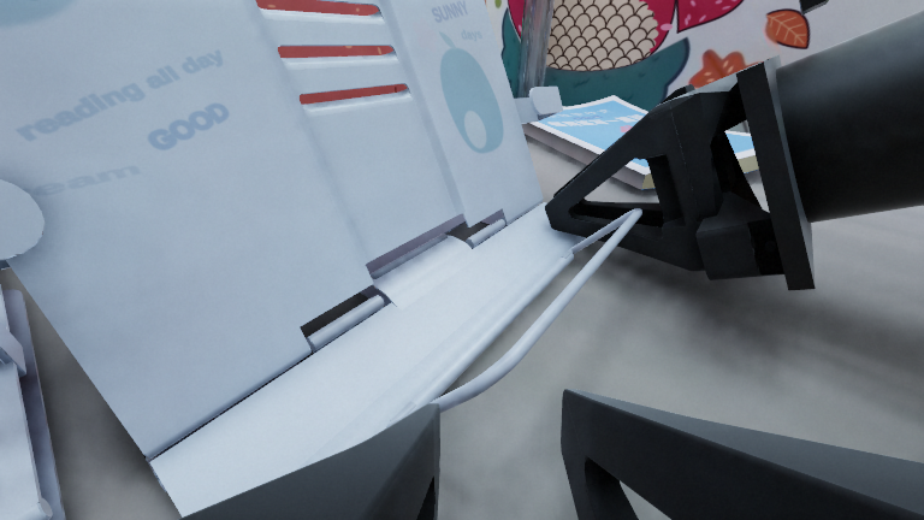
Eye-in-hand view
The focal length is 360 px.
I need to point straight at the surface at (x=71, y=283). How much left/right, how much up/down?
Left by 0.094 m, up by 0.030 m.

What's the straight-line gap from fingertip to the surface at (x=34, y=188)?
0.112 m.

lateral delta fingertips to the surface at (x=81, y=41)
Left by 0.097 m.

State the up/down offset of the surface at (x=81, y=41) from the gripper's pointing line in the end effector's frame.
Up by 0.085 m.

